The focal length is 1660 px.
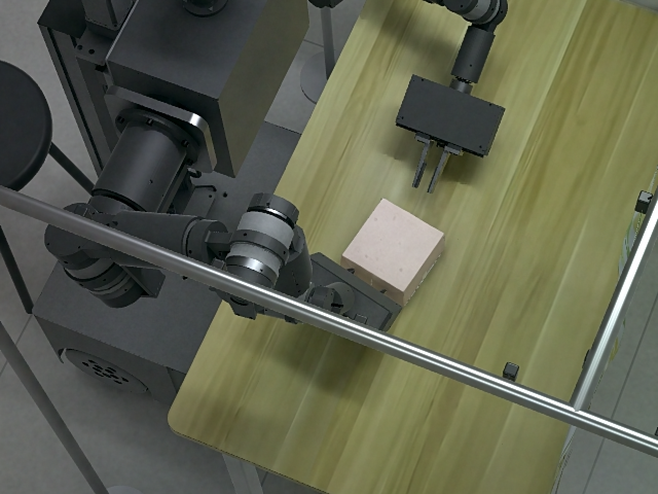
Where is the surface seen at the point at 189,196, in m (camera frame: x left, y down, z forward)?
(0.266, -0.097, 3.164)

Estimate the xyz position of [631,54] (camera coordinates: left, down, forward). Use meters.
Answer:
(-0.519, -0.330, 2.839)

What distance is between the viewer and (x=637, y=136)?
277.6 centimetres

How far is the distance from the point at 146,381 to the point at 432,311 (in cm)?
78.9

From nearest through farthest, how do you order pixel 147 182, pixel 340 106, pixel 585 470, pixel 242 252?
pixel 242 252 → pixel 147 182 → pixel 340 106 → pixel 585 470

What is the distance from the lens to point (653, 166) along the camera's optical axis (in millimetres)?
2753

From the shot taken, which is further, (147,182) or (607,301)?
(607,301)

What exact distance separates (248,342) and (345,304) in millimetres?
313

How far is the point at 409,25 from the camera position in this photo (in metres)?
2.881

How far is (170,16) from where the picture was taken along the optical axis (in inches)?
91.31

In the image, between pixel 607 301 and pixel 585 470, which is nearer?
pixel 607 301

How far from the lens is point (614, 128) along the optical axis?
2.784m

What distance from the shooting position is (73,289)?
3.157 metres

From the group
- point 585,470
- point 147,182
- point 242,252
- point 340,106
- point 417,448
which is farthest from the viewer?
point 585,470

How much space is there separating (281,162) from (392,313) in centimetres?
84.8

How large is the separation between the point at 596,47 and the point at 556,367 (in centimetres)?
58.8

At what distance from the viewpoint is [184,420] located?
2612 millimetres

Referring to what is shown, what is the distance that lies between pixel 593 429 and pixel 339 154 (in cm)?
121.9

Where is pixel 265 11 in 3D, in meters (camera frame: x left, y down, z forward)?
(0.089, -0.331, 2.335)

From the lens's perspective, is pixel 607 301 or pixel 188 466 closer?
pixel 607 301

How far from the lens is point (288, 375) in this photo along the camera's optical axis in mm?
2635

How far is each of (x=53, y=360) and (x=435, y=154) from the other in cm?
108.3

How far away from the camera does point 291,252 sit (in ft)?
7.136
